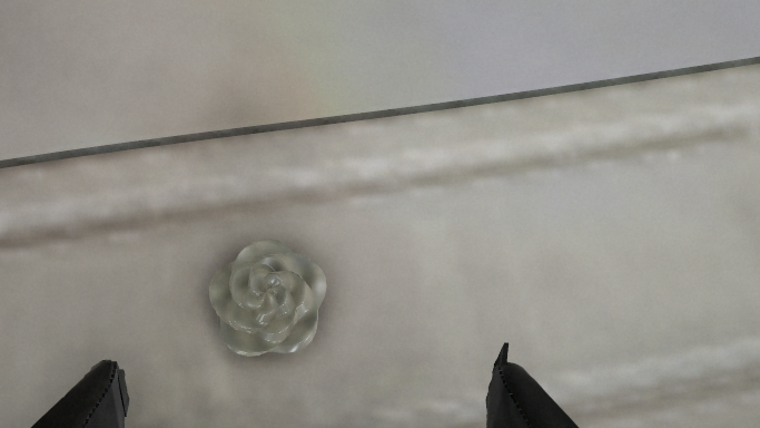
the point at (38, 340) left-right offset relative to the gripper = 3 in left
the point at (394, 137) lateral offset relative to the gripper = 1 in right
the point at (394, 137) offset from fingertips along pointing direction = 4 in
